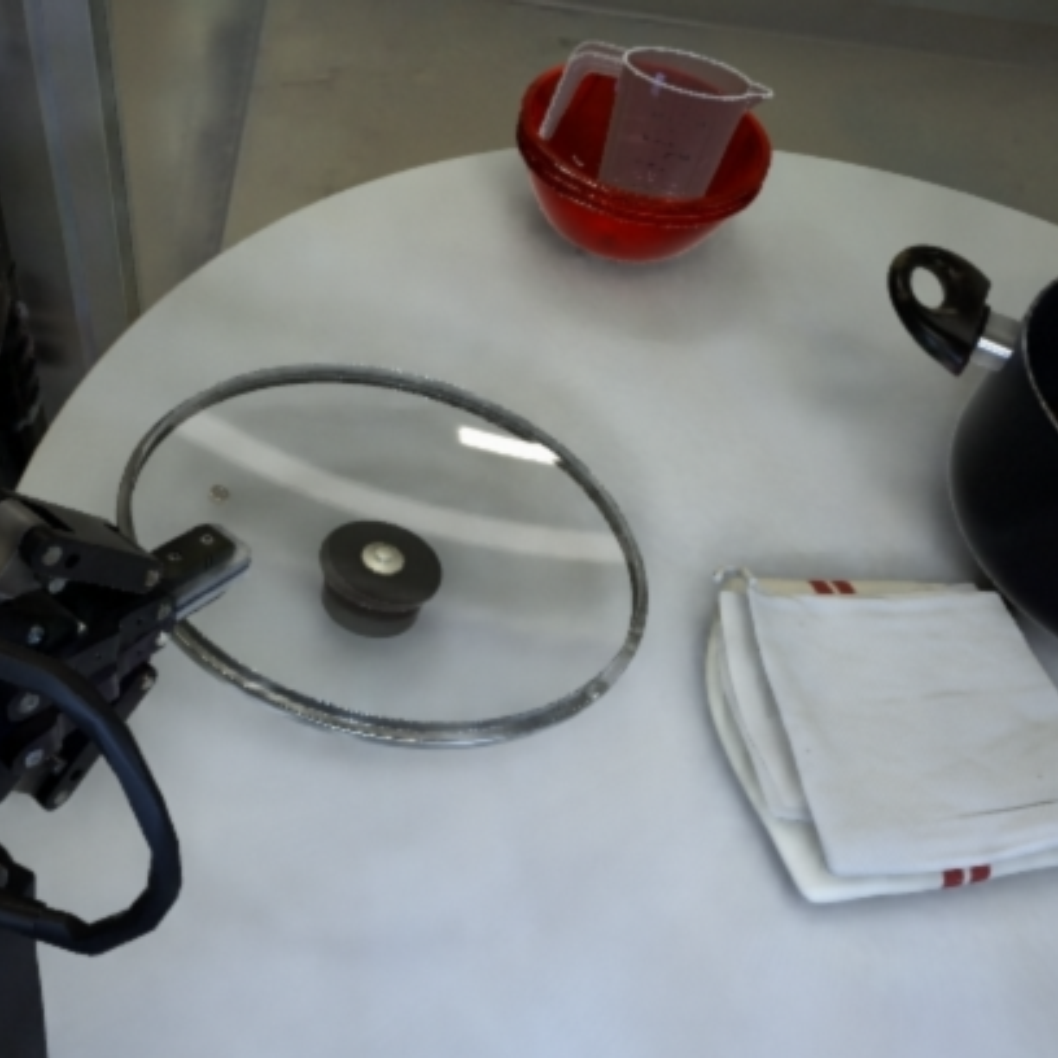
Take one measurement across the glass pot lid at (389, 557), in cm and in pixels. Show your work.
True size ≈ 24.5 cm
Edges: (119, 490), (645, 622)
Size in the image = sqrt((645 - 119)^2 + (622 - 490)^2) = 542 px
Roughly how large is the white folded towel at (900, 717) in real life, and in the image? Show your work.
True size ≈ 17.0 cm
Edges: (721, 743), (1057, 695)
Size in the image = sqrt((1057 - 721)^2 + (743 - 695)^2) = 339 px
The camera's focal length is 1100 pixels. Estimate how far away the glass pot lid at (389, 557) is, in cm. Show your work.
Distance = focal length * true size / size in the image = 1100 * 24.5 / 542 = 49.7 cm
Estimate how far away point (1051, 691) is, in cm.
53.1
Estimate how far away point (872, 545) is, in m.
0.604
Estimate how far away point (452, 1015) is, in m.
0.435
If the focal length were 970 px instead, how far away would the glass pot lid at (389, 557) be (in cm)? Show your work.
Distance = focal length * true size / size in the image = 970 * 24.5 / 542 = 43.8 cm
